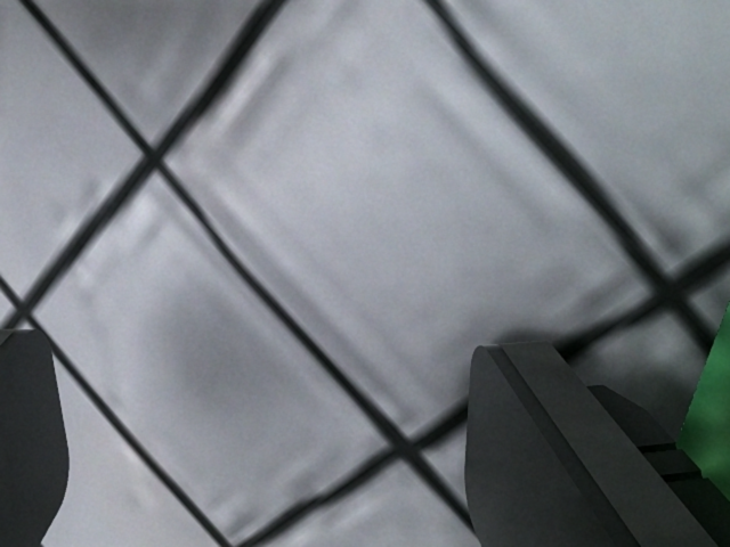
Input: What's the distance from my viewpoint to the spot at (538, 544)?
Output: about 7 cm
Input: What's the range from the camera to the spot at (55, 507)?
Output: about 9 cm
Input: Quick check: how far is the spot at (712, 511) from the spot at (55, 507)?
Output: about 7 cm
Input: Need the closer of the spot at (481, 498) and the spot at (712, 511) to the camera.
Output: the spot at (712, 511)
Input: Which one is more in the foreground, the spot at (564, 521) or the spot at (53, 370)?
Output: the spot at (564, 521)
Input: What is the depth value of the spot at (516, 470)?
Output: about 7 cm
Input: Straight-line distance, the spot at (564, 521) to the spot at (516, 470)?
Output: about 1 cm
